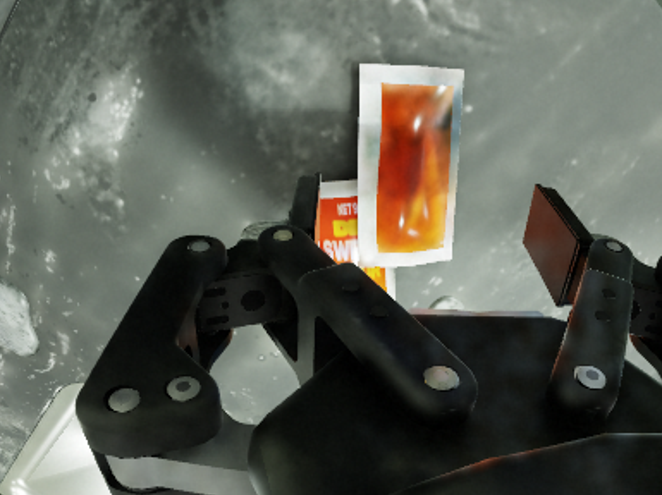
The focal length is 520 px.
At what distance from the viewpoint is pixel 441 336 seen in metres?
0.095

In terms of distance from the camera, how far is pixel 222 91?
0.652ft

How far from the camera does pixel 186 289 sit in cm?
10.1

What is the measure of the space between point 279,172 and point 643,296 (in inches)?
5.82

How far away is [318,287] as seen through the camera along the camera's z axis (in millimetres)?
97

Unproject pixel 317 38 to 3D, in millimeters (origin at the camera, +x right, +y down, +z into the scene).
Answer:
(-4, -79, 188)

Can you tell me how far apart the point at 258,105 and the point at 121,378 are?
0.145 meters

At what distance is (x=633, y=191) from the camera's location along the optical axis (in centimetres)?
21.2

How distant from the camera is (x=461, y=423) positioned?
0.076 m

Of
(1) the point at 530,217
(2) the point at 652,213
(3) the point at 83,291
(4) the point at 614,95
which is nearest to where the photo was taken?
(1) the point at 530,217

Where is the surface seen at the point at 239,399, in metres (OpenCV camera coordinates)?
(-0.050, 0.086, 0.281)

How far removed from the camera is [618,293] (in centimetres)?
9.6

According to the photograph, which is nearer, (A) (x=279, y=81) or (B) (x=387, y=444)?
(B) (x=387, y=444)

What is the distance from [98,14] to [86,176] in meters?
0.074

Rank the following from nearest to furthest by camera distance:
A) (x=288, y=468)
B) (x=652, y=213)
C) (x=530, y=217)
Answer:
(x=288, y=468) < (x=530, y=217) < (x=652, y=213)

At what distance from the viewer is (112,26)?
18.5 cm

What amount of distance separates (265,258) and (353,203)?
10.4 centimetres

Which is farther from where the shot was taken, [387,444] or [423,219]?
[423,219]

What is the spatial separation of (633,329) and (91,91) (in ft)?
0.708

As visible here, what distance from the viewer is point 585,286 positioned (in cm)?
9.9

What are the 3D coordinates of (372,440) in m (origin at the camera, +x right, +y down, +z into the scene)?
(0.006, 0.029, 0.074)

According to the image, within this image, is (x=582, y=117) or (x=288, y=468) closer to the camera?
(x=288, y=468)

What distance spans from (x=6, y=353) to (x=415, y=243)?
0.832ft
